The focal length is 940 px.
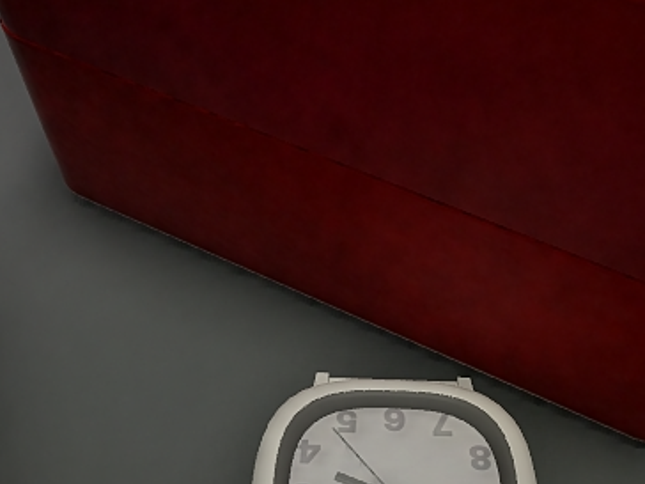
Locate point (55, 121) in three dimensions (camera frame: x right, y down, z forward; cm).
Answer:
(-3.8, -1.7, 13.3)

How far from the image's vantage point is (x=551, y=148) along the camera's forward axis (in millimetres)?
89

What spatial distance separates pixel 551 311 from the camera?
4.39 inches

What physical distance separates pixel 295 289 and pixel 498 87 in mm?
61

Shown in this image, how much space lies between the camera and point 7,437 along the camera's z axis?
0.427 ft

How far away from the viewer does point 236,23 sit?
97 millimetres

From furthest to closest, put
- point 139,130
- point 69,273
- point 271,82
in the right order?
point 69,273 > point 139,130 > point 271,82

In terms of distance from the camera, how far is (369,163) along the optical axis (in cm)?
10.6

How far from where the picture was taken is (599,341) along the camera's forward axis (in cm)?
11.2

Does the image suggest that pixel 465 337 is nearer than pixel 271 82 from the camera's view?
No

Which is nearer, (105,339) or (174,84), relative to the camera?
(174,84)

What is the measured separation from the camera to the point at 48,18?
113 mm

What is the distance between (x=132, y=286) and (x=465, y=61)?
75 millimetres

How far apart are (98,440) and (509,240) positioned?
64 millimetres

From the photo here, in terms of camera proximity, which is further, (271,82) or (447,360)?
(447,360)

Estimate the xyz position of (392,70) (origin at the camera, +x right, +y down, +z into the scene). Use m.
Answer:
(0.007, -0.017, 0.091)

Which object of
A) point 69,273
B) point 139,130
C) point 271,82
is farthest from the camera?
point 69,273

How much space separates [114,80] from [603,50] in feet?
0.209

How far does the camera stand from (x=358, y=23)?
0.089 meters

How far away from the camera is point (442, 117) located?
94 millimetres

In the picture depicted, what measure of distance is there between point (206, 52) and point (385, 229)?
3.1cm

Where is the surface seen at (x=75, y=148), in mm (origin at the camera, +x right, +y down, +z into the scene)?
(-36, -14, 137)
